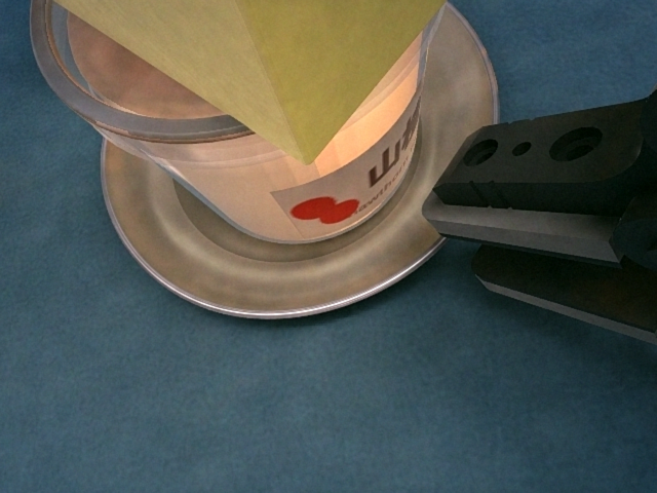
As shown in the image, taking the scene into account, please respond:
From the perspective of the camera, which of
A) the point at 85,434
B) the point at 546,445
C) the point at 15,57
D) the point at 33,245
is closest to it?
the point at 546,445

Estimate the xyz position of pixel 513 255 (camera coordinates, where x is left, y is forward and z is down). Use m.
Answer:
(-0.043, 0.083, 0.002)

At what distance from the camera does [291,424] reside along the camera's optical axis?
0.106 meters

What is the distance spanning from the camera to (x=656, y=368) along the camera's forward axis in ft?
0.313

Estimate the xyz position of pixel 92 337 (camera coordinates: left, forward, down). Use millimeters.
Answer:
(83, 124, 32)

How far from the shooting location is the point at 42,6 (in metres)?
0.069

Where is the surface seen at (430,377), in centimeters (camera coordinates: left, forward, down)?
(-3.0, 10.4, 3.8)

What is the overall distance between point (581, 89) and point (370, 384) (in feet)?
0.401

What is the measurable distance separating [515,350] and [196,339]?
100 millimetres

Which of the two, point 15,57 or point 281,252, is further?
point 15,57

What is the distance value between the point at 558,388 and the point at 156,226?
13.7 centimetres

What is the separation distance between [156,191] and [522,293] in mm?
125

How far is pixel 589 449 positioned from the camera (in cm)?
9.3

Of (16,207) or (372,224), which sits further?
(16,207)

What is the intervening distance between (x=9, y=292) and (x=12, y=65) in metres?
0.116

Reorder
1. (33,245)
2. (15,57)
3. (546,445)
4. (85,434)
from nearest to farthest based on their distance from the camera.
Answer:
1. (546,445)
2. (85,434)
3. (33,245)
4. (15,57)

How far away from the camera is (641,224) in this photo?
3.9 cm

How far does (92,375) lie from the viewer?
120 mm

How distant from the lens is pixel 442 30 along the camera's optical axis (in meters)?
0.124

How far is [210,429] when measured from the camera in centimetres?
10.9

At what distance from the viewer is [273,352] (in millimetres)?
113

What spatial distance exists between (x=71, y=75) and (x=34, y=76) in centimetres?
14.7

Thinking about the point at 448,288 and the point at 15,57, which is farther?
the point at 15,57
